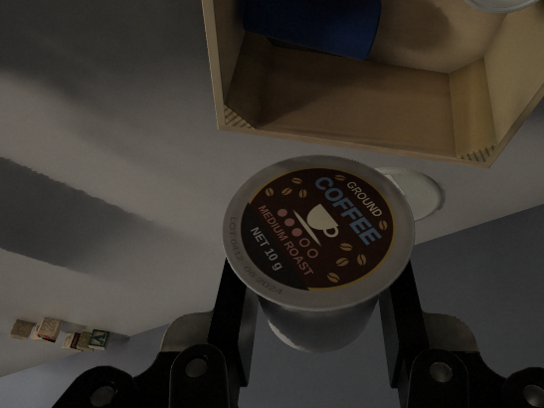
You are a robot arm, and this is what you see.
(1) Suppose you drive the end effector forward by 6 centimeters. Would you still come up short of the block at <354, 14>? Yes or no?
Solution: yes
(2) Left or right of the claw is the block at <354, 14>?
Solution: right
